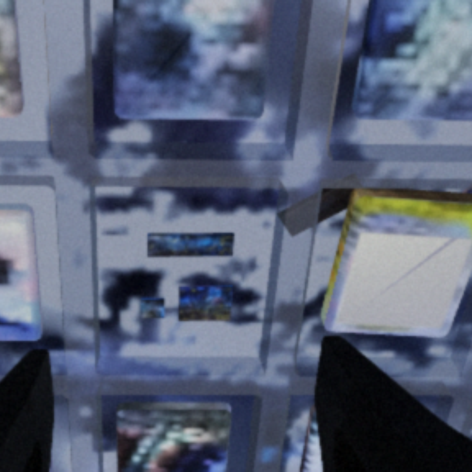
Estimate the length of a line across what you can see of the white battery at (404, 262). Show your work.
True span ~ 2.7 cm
Edge pixels: (337, 245), (468, 278)
Apparent span = sqrt((468 - 337)**2 + (278 - 245)**2) = 135 px
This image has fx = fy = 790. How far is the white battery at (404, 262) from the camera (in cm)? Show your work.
Distance = focal length * true span / apparent span = 790 * 2.7 / 135 = 15.8 cm
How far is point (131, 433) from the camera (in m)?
0.181
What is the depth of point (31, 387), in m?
0.111
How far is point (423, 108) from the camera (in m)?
0.138
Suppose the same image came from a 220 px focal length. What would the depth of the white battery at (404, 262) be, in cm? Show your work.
Distance = focal length * true span / apparent span = 220 * 2.7 / 135 = 4.4 cm
